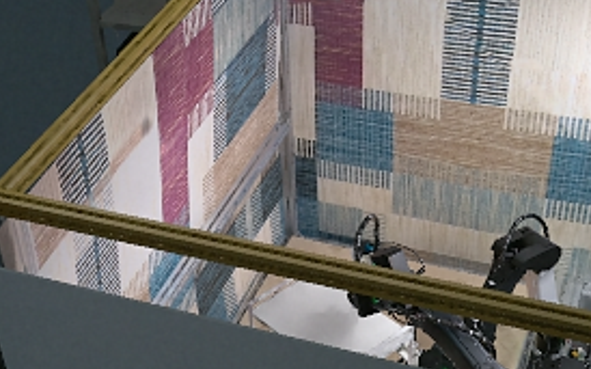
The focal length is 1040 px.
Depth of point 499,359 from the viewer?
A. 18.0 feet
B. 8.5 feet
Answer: B
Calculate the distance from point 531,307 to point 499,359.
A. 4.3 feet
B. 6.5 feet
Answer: A
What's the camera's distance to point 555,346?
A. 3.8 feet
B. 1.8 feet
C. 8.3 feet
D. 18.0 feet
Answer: C
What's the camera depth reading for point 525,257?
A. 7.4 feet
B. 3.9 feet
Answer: A
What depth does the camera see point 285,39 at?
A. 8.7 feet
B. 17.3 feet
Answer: A
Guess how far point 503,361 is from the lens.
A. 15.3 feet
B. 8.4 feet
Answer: B
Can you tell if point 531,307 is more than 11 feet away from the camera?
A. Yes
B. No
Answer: B
